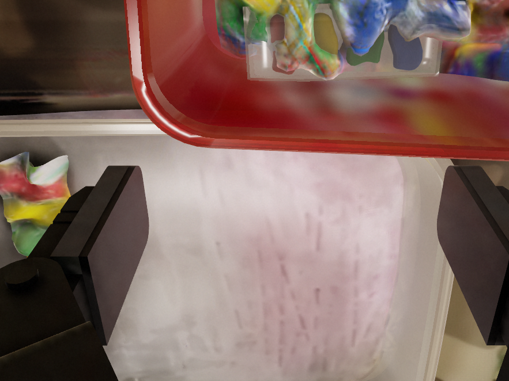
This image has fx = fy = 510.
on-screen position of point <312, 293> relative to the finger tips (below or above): below
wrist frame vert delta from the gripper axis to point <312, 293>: down: 4 inches
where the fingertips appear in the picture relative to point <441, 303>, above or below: above
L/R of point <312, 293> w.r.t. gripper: right
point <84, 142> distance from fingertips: 5 inches
